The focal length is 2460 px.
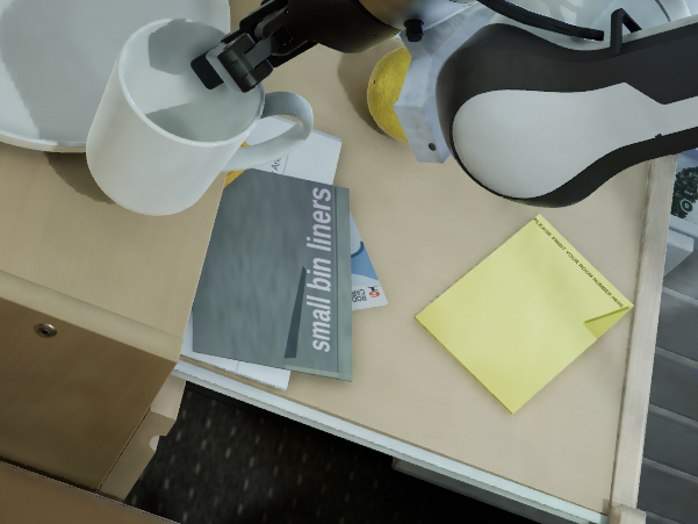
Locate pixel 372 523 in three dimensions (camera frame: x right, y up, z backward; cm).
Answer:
(2.3, -25.4, -239.3)

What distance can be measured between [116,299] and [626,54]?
1.486 feet

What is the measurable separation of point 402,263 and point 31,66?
285 mm

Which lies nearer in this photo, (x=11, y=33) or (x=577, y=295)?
(x=11, y=33)

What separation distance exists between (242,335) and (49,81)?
8.11 inches

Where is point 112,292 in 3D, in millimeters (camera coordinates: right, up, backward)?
(-147, -19, -1527)

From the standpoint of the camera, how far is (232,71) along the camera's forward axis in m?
1.41

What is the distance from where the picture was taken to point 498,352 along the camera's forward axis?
1659 mm

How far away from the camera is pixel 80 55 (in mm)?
1611

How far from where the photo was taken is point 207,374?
1.57m

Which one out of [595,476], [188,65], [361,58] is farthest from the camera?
[361,58]

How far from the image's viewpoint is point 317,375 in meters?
1.59

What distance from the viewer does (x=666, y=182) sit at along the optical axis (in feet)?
5.92

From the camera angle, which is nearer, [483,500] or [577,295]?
[577,295]

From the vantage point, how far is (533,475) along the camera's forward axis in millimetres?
1617

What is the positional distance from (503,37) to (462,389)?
446 mm

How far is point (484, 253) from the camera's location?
1.71 m
